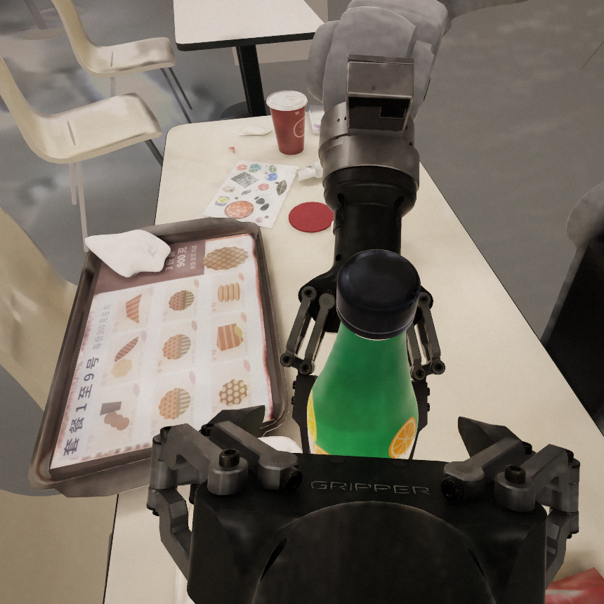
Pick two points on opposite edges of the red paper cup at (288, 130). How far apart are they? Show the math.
True size ≈ 6.9 cm
Edges: (274, 131), (304, 129)
Size in the image = √((304 − 274)² + (131 − 129)²) = 30 px
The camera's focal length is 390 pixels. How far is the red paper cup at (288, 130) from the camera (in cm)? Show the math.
Depth = focal length × true size / size in the image = 390 × 6.9 / 30 = 89.7 cm
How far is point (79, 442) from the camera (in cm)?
47.6
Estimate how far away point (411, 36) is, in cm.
28.8
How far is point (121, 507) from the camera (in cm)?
43.5
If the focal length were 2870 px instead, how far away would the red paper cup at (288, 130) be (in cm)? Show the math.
Depth = focal length × true size / size in the image = 2870 × 6.9 / 30 = 660.1 cm
